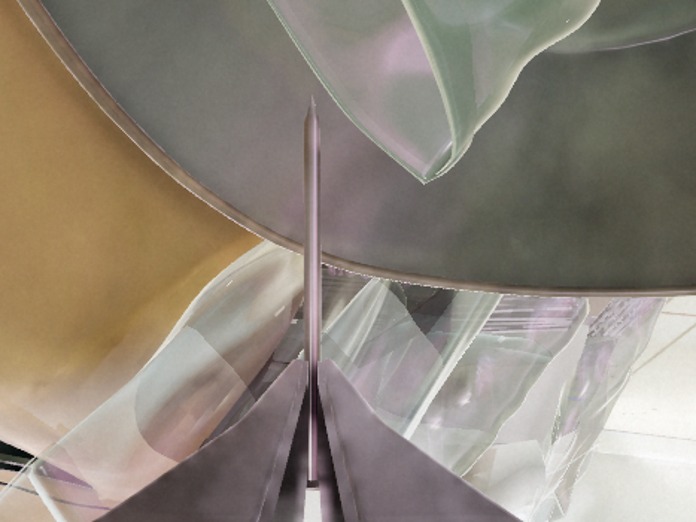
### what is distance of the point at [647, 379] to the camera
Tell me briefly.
Looks like 65 centimeters.

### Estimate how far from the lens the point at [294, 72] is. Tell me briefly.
Around 17 centimeters.

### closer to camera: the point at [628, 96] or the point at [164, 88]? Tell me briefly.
Should be the point at [164, 88].

